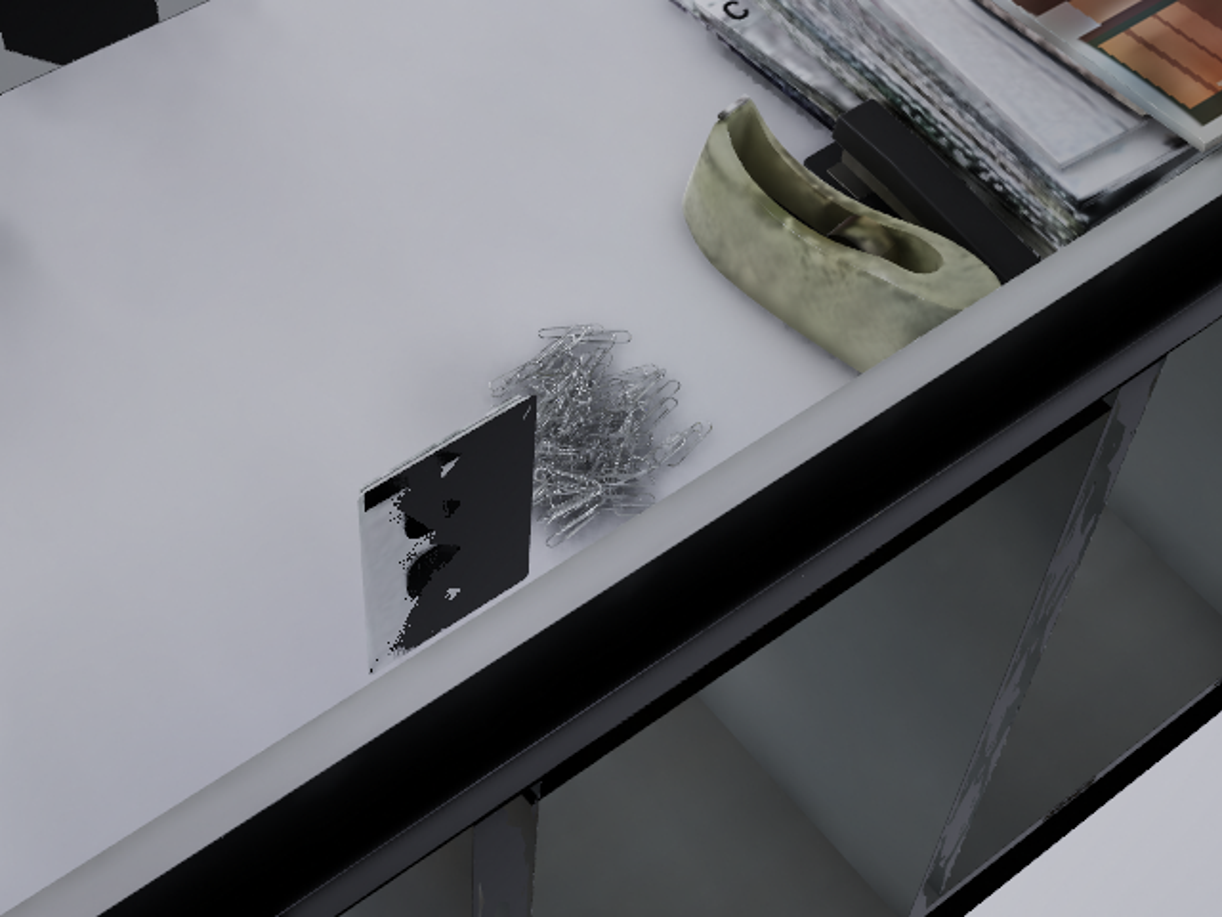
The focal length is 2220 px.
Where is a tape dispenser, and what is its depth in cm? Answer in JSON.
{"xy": [860, 306], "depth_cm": 108.9}
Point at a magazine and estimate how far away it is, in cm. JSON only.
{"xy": [1137, 161], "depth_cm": 110.6}
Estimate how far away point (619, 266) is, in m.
1.142
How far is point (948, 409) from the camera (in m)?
1.034
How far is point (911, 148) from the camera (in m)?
1.131
